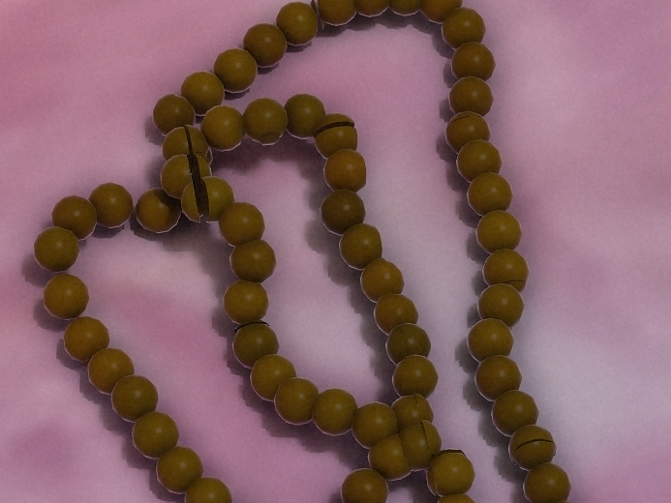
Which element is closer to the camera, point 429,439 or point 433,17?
point 429,439

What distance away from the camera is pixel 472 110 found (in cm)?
58.3

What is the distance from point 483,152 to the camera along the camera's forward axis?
57.5 cm

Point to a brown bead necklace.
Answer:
(397, 446)

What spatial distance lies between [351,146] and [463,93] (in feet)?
0.076

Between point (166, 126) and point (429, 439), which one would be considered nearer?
point (429, 439)

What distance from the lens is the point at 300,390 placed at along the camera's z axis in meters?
0.551

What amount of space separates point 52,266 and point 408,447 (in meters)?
0.068

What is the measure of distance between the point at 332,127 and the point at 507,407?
58 mm

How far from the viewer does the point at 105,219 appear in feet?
1.873

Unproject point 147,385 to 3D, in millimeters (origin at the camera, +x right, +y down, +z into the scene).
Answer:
(-30, 22, 553)

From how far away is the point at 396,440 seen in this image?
1.794 feet

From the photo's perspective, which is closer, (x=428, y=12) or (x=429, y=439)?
(x=429, y=439)

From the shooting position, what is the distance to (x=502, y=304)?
0.562 metres

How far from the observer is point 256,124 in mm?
570

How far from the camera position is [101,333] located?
0.560 metres

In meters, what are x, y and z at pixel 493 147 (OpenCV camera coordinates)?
(0.027, -0.017, 0.577)

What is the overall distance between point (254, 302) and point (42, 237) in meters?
0.037
